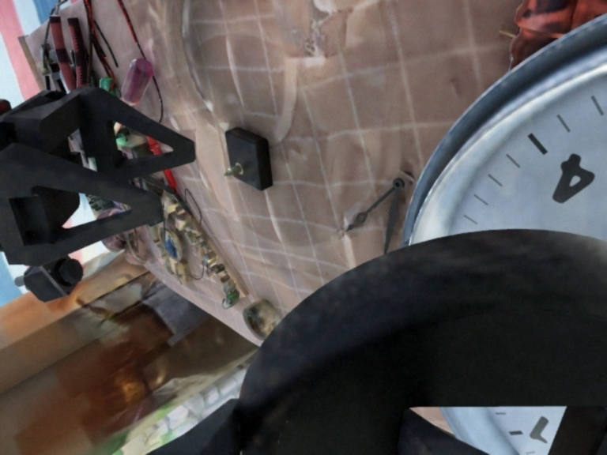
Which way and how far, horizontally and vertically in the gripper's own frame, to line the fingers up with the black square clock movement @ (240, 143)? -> 5.6 centimetres left and 5.4 centimetres up
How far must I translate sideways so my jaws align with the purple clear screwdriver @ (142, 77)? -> 16.7 centimetres left
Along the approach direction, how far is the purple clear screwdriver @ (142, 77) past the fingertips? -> 39.1 centimetres
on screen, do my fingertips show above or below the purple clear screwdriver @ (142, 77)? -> below
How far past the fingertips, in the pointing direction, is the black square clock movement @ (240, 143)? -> 29.3 centimetres
